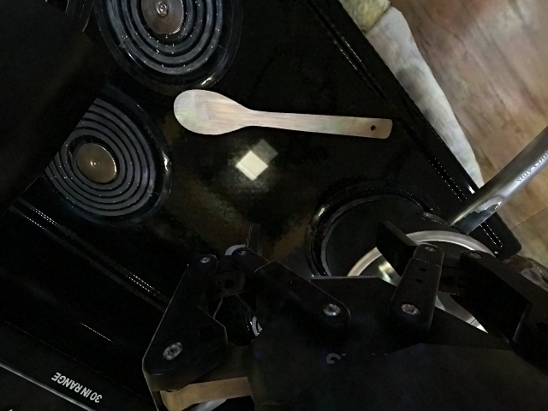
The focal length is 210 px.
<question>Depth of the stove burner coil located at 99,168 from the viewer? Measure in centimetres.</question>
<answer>~33.7 cm</answer>
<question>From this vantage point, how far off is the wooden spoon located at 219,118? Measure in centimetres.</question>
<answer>~30.4 cm</answer>
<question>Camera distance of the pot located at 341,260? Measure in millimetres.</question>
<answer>~273 mm</answer>
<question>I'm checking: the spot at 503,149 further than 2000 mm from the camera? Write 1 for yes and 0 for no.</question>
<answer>0</answer>
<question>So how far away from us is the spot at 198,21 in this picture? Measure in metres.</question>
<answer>~0.258 m</answer>
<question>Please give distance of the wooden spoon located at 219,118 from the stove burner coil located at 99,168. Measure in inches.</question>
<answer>~8.3 in</answer>
